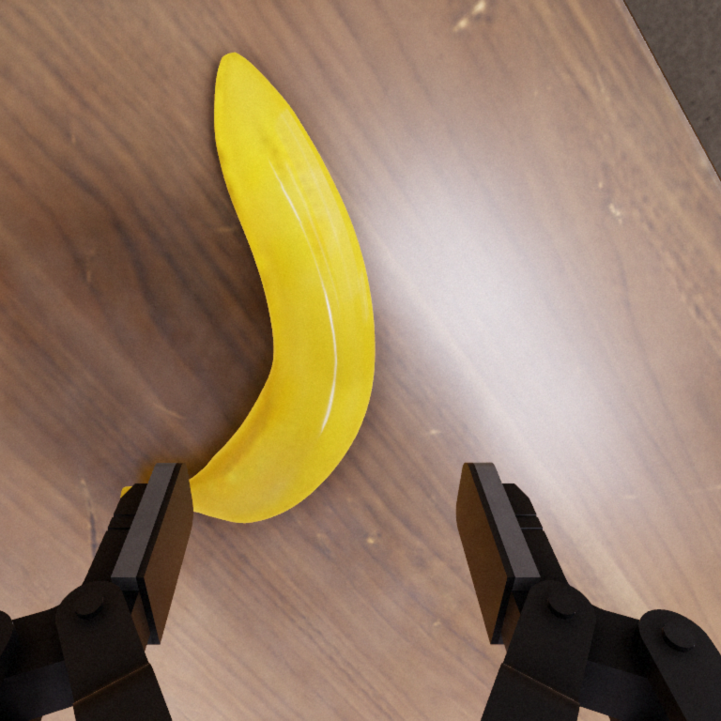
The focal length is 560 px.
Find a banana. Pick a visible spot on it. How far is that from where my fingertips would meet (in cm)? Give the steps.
Where the fingertips would meet: at (324, 484), depth ≈ 14.9 cm
Banana: at (290, 190), depth ≈ 16.9 cm
Forward = object depth − fingertip depth = 16.9 − 14.9 = 2.0 cm
Right of the fingertips ≈ -1.0 cm
Down from the fingertips ≈ -8.5 cm
Straight-line distance = √(forward² + right² + down²) = √(2.0² + (-1.0)² + (-8.5)²) = 8.8 cm
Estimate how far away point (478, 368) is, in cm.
21.8
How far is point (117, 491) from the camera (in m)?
0.232
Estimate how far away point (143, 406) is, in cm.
22.1
